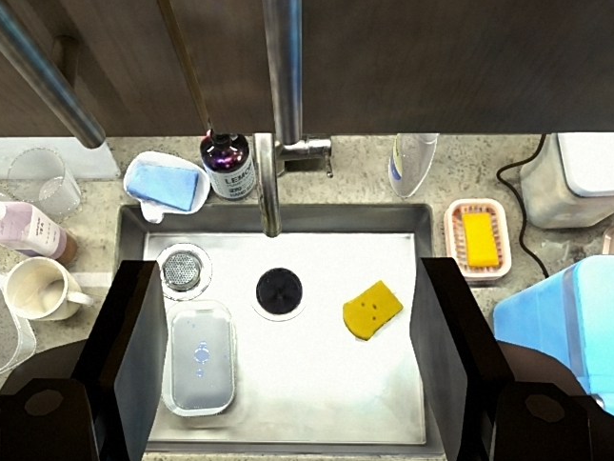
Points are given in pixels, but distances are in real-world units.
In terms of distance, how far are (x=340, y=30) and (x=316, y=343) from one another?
2.759 ft

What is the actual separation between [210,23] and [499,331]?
716 millimetres

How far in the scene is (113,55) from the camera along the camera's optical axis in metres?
0.24

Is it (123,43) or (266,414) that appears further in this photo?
(266,414)

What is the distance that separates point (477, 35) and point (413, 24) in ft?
0.09

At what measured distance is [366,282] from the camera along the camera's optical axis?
104.8 cm

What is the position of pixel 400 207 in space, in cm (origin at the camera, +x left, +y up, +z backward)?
(-15.6, 3.9, -94.5)

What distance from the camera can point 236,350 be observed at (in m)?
1.01

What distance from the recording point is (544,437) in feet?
0.24

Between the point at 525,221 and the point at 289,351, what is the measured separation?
461mm

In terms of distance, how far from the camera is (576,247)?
908 millimetres

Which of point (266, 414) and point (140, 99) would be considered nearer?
point (140, 99)

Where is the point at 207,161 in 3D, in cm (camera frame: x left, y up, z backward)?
(14.7, 10.0, -80.3)

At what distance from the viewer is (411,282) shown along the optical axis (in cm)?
104.5

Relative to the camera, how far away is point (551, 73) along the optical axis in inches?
10.12

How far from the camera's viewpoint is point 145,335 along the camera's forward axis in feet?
0.33

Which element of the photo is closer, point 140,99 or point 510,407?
point 510,407
